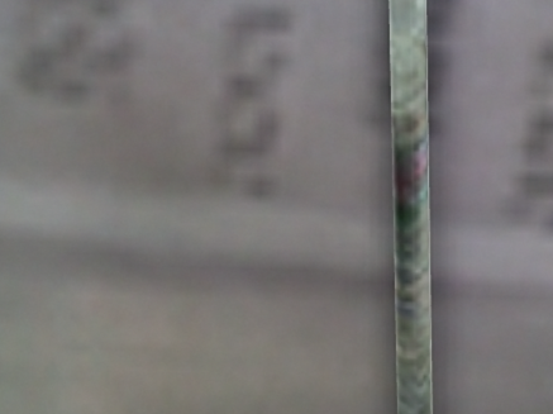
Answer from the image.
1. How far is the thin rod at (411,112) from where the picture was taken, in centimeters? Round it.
14 cm
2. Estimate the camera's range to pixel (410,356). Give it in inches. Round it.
6 in
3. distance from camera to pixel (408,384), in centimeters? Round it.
15 cm
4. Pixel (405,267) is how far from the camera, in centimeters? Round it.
15 cm
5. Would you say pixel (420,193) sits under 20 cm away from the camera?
yep
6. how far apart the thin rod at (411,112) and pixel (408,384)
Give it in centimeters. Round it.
4 cm
